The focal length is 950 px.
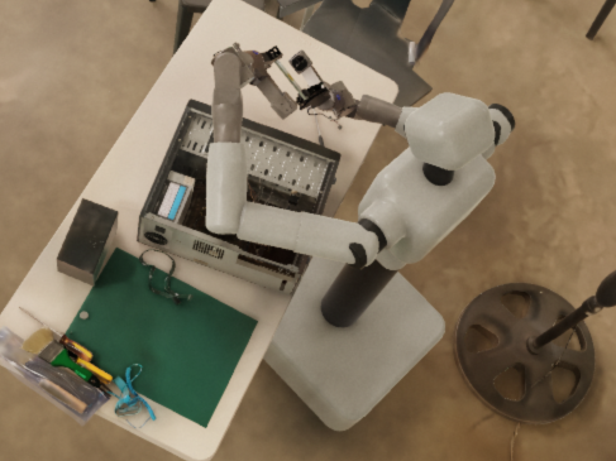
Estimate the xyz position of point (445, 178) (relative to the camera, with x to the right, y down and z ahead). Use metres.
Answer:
(0.303, -0.114, 2.083)

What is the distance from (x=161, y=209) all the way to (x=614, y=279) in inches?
51.29

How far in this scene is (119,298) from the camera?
2.37 meters

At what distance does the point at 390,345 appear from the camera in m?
2.98

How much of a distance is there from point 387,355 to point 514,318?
59.6cm

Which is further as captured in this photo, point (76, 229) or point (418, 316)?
point (418, 316)

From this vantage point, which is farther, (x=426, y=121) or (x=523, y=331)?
(x=523, y=331)

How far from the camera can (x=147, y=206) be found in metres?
2.29

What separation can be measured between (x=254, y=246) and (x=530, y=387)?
130.9 centimetres

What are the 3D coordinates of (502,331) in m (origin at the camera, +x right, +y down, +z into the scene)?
(0.676, 0.351, 3.296)

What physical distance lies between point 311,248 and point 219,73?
41.8 centimetres

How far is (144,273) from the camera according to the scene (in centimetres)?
240.9

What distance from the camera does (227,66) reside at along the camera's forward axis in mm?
2005

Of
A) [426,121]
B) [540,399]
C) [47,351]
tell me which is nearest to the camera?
[426,121]

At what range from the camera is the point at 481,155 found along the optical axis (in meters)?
2.17

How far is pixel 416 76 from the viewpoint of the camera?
3176mm

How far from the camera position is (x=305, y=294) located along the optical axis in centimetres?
299.3
